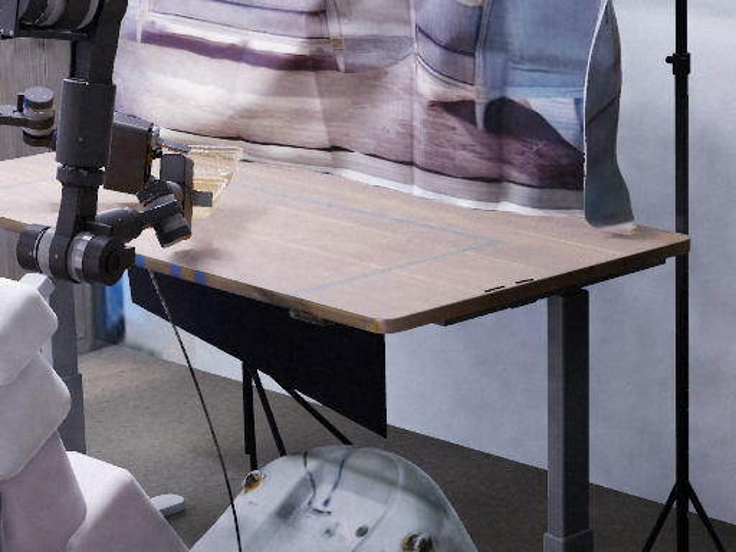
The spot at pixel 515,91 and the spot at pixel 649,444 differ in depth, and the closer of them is the spot at pixel 515,91.
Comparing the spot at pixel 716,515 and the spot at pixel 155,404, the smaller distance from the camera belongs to the spot at pixel 716,515.
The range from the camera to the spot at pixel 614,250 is 415 cm.
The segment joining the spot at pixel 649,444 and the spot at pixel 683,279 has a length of 108 cm.
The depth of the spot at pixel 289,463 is 499 cm.
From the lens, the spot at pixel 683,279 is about 442 cm away.
